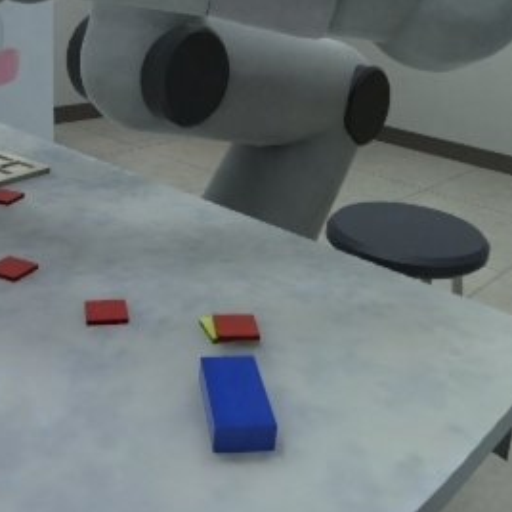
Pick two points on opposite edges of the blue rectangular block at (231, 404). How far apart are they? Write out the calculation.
Real size ~ 3.1 cm
Edge pixels: (204, 410), (267, 398)
Size in the image = sqrt((267 - 204)**2 + (410 - 398)**2) = 64 px
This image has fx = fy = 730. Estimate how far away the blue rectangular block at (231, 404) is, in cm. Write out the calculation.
Distance = focal length * real size / size in the image = 730 * 3.1 / 64 = 35.4 cm
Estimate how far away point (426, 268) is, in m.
1.315
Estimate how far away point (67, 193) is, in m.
0.669
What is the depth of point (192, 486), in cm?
32.2
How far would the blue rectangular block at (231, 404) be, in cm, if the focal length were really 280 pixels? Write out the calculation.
Distance = focal length * real size / size in the image = 280 * 3.1 / 64 = 13.6 cm
